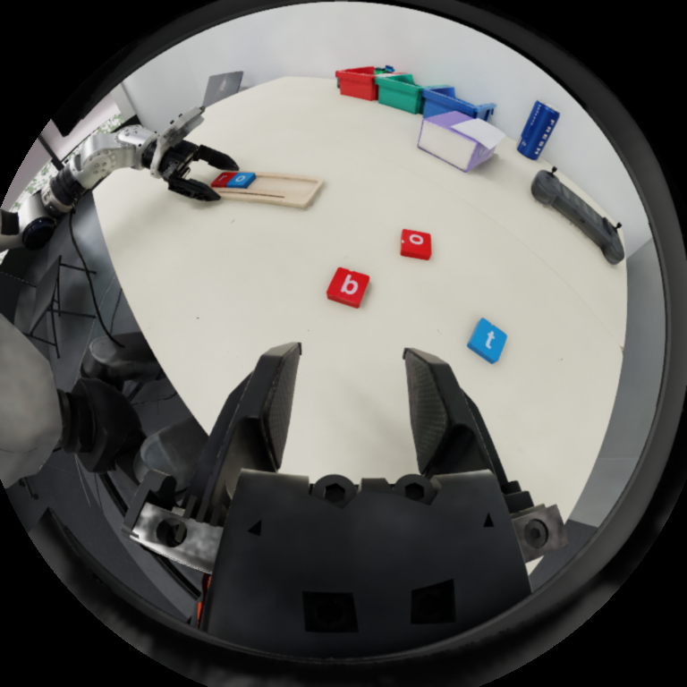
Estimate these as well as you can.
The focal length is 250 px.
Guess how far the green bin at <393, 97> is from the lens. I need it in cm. ~37.1 cm
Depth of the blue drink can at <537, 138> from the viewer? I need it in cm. ~28.7 cm
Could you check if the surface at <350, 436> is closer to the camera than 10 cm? no
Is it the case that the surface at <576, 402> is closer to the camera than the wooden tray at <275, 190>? yes
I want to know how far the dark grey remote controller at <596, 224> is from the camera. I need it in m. ~0.239 m
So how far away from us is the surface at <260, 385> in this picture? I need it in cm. ~6.4 cm
